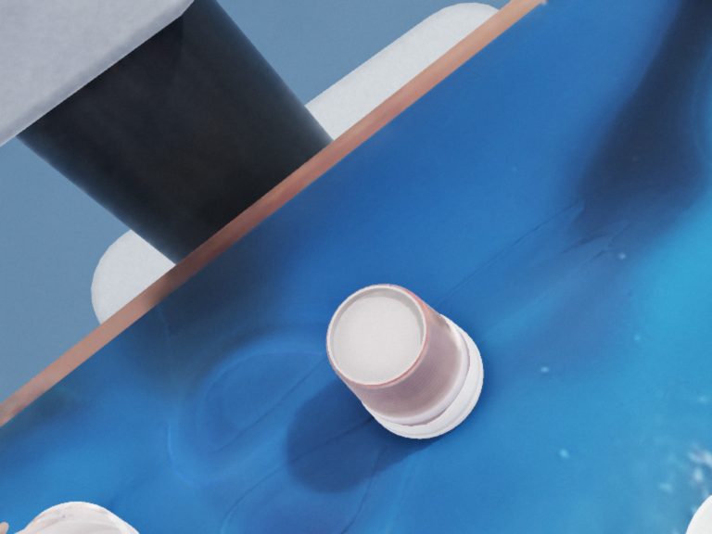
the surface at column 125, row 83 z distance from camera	29.0 inches
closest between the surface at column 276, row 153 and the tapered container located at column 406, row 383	The tapered container located at column 406, row 383
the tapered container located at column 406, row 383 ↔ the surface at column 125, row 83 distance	8.2 inches
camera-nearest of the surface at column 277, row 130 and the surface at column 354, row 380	The surface at column 354, row 380
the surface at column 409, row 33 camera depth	55.1 inches
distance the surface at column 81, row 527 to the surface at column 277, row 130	10.4 inches
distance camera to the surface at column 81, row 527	28.3 inches
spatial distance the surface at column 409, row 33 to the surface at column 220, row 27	24.3 inches
